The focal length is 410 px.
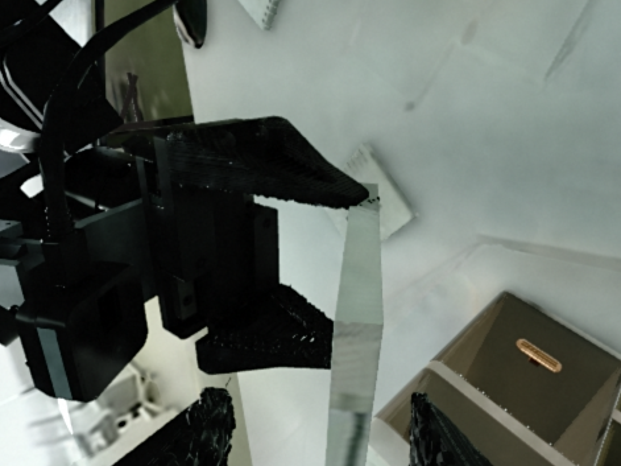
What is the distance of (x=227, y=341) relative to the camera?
0.679ft

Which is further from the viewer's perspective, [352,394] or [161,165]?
[161,165]

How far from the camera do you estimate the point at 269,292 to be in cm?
24.8

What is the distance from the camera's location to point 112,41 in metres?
0.17

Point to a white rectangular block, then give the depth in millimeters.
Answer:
(342, 441), 111 millimeters

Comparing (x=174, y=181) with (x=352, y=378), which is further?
(x=174, y=181)

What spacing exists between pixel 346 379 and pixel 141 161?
137 mm

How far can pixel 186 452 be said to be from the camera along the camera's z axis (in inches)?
2.79

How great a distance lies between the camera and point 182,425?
7.7 cm

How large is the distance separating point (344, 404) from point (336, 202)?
76 mm

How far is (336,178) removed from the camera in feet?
0.56

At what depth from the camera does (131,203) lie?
20.0cm

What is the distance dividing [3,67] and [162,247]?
114 mm

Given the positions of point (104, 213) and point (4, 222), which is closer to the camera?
point (4, 222)

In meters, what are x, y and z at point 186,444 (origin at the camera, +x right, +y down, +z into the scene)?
(-0.020, 0.035, 0.071)

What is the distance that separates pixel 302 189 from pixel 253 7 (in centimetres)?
42.4

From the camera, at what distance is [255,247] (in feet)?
0.76

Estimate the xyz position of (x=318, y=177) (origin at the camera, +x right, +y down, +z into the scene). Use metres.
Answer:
(0.004, -0.024, 0.172)
